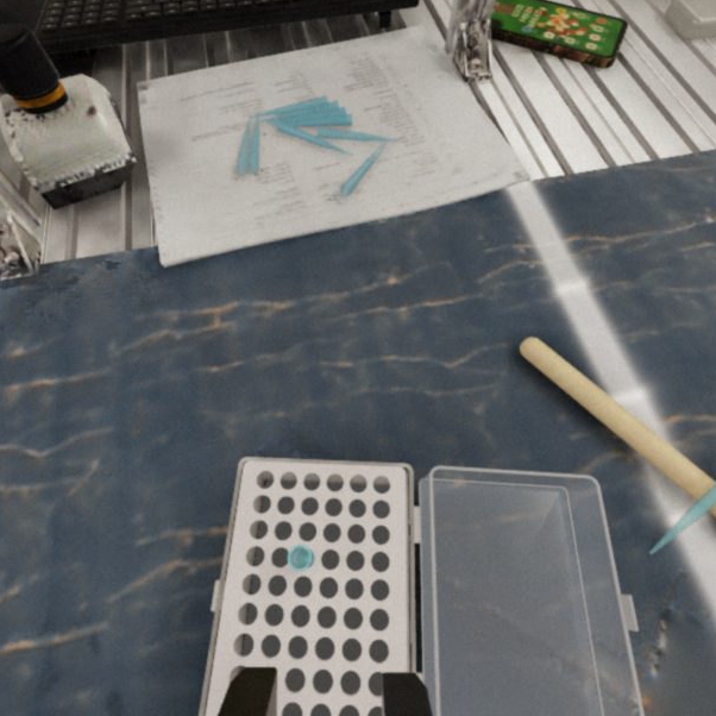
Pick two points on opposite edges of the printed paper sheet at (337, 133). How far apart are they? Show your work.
Physical size ~ 29.7 cm
Edge pixels: (147, 175), (478, 103)
Size in pixels = sqrt((478 - 147)**2 + (175 - 103)**2) = 339 px
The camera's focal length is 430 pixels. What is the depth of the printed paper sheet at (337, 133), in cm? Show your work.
Depth = focal length * physical size / size in pixels = 430 * 29.7 / 339 = 37.7 cm
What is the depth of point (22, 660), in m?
0.215
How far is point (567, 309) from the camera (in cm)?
30.5
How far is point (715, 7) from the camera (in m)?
0.439
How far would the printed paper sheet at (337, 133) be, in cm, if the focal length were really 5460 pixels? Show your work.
Depth = focal length * physical size / size in pixels = 5460 * 29.7 / 339 = 478.4 cm
